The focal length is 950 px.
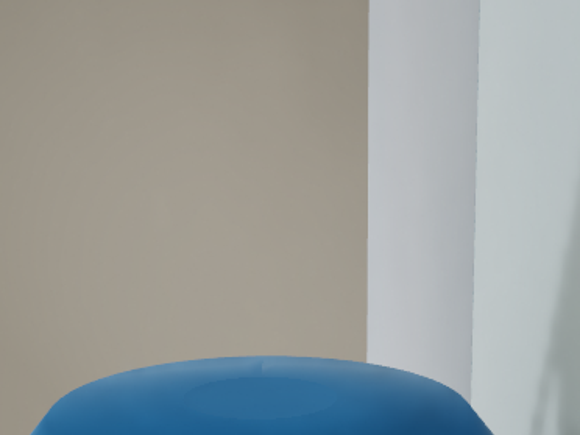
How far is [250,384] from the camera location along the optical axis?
0.129m

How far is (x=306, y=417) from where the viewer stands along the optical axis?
0.373ft

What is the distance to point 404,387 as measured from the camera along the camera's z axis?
0.129 meters

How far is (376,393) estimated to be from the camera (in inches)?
4.92

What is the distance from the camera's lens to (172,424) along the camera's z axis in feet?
0.367

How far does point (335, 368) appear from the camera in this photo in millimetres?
140

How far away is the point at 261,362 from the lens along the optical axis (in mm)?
144

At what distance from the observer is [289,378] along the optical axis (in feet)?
0.433
